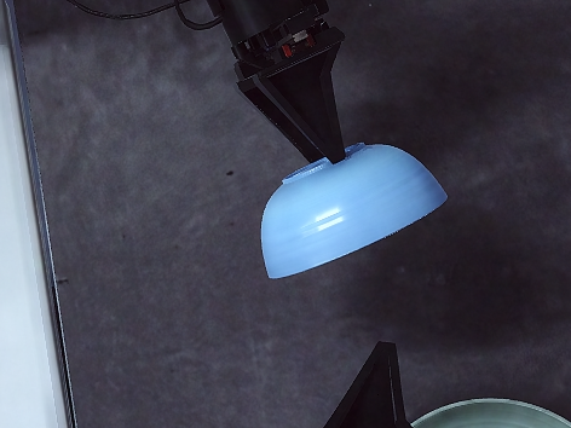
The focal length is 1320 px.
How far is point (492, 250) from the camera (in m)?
1.03
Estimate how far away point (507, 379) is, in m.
1.00
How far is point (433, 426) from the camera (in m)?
0.98
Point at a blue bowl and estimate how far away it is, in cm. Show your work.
Location: (305, 215)
Edges: (261, 240), (423, 165)
Apparent size = √((423 - 261)² + (240 - 165)²) = 179 px
Actual size ≈ 12.0 cm
Distance = focal length · actual size / apparent size = 1320 · 12.0 / 179 = 88.5 cm
